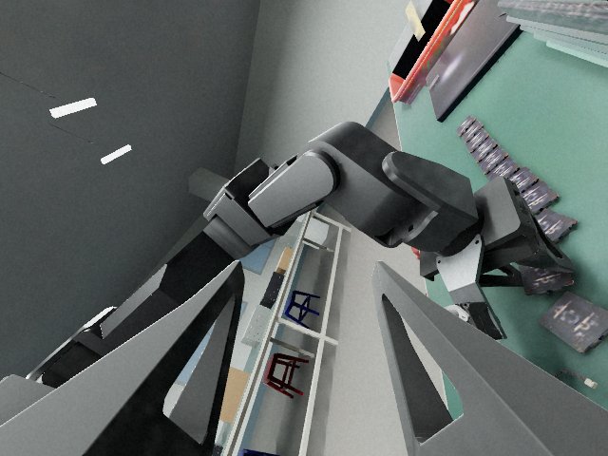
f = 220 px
**Any idea how far the point at (408, 207) is from the flat dark slab at (478, 49)? Answer in a sentence.**
The estimated distance from the flat dark slab at (478, 49) to the point at (408, 207) is 23.9 inches.

**Any idea how far the dark circuit board at (571, 324) is from the point at (360, 415)? Answer in a sentence.**
The estimated distance from the point at (360, 415) to the dark circuit board at (571, 324) is 70.5 inches.

**Any idea how far the point at (463, 117) is from the point at (546, 84)? Answer in a sentence.**
The estimated distance from the point at (546, 84) to the point at (463, 117) is 6.7 inches.

**Any idea how far the point at (406, 162) is from the point at (414, 180)? Answer in a sentence.**
The estimated distance from the point at (414, 180) to the point at (406, 162) is 0.8 inches.

